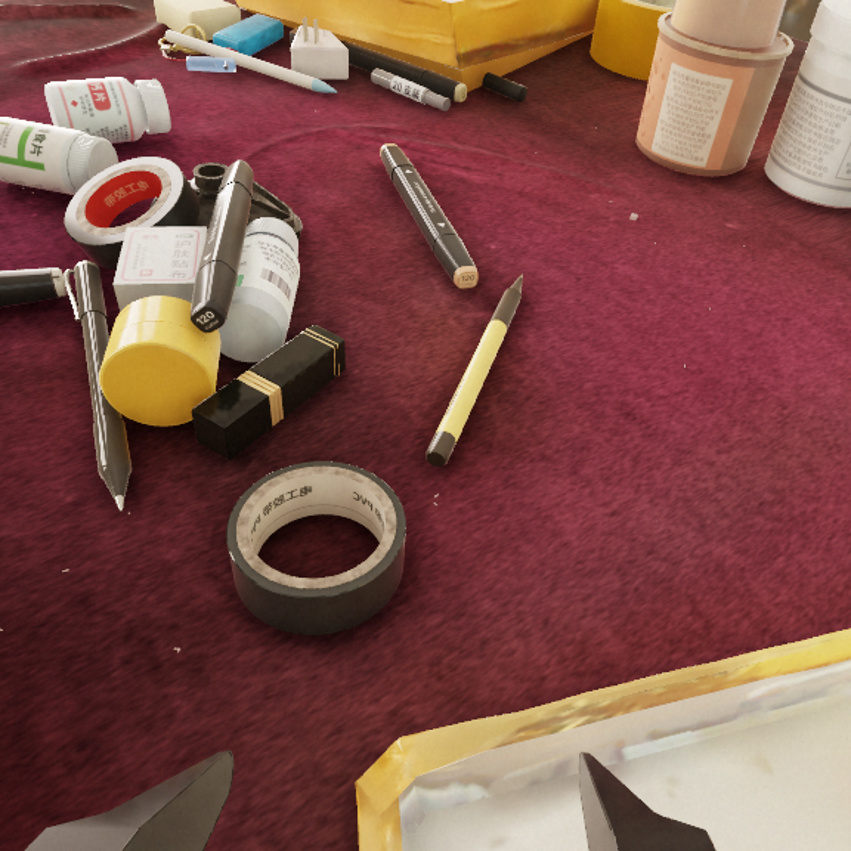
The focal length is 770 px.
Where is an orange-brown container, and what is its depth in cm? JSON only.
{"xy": [708, 101], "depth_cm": 49.9}
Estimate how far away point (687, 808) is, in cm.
21.7
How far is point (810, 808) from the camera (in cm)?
22.1
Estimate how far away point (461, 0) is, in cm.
54.9
